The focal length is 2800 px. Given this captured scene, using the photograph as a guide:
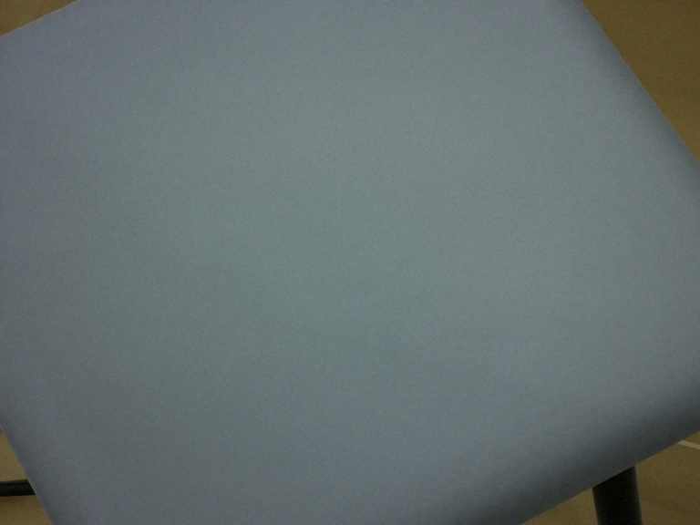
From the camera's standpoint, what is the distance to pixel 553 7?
1.242 metres

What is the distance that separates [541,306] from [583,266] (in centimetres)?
2.6

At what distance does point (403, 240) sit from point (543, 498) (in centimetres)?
12.6

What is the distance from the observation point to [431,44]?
1.236 meters

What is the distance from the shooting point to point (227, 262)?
3.894 feet

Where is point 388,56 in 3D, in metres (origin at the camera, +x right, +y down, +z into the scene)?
(0.017, -0.091, 1.234)

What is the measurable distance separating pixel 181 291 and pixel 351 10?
0.519ft

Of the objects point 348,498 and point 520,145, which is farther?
point 520,145

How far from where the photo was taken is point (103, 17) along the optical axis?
1255 mm

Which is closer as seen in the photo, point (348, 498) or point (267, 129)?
point (348, 498)

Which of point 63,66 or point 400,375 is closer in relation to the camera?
point 400,375

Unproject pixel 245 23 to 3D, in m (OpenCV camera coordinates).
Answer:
(-0.047, -0.107, 1.248)

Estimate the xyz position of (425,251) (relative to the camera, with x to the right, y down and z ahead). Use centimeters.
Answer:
(3.2, -0.5, 118.3)

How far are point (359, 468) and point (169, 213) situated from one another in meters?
0.148

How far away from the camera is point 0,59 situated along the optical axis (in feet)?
4.093

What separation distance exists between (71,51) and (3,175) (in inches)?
2.73

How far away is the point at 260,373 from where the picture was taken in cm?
115.9

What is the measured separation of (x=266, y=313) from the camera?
1.174 metres

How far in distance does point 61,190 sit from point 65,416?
0.110 meters

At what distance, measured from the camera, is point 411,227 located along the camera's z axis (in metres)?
1.190

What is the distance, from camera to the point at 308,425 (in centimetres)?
114.6
